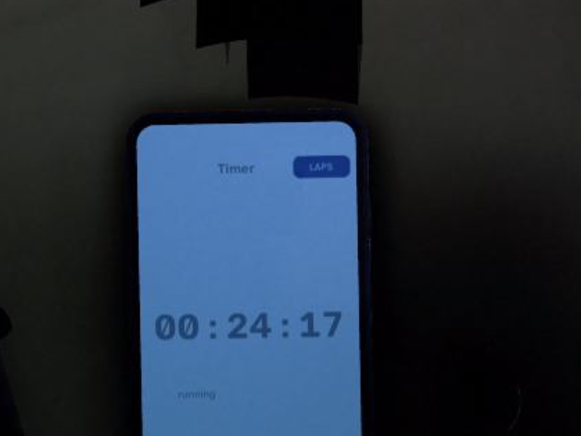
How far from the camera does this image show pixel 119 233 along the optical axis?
0.530ft

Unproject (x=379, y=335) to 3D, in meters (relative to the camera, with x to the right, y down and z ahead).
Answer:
(0.030, 0.040, 0.162)

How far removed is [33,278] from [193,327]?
0.196 feet

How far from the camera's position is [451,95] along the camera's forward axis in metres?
0.162

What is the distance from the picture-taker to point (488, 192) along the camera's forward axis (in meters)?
0.162

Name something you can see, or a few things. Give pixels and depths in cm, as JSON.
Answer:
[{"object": "smartphone", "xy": [219, 220], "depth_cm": 15.1}]

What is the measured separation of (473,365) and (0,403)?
0.370ft

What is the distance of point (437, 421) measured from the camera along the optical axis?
0.114m

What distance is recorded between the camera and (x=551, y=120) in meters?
0.162

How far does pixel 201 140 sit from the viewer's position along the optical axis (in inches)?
5.95

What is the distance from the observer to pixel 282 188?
151 mm

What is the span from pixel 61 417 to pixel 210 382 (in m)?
0.056

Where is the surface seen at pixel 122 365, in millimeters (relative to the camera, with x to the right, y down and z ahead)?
(-58, 51, 162)

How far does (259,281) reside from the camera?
0.151 m

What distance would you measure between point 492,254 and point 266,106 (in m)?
0.093
